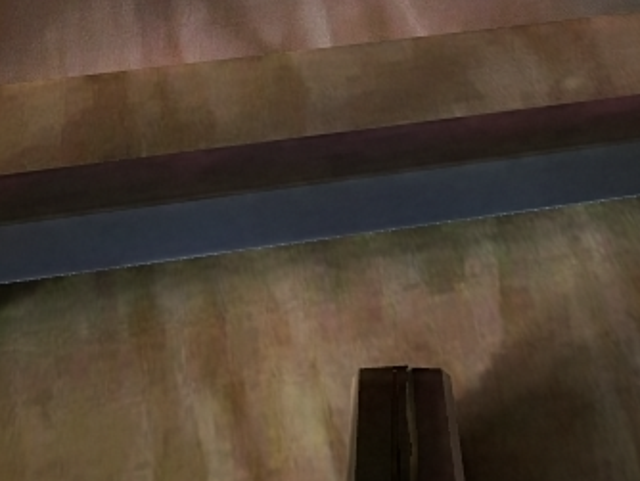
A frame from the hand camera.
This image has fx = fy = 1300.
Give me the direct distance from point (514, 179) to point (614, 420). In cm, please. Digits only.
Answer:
3.6
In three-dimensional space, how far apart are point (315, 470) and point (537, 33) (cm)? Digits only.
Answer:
10.9
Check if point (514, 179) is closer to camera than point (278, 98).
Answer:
Yes
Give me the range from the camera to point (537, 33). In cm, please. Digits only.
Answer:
24.2
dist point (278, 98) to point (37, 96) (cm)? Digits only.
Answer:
4.3
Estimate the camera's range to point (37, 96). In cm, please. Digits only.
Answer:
23.3
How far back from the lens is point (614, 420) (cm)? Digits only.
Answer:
17.2
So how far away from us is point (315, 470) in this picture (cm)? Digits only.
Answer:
16.8
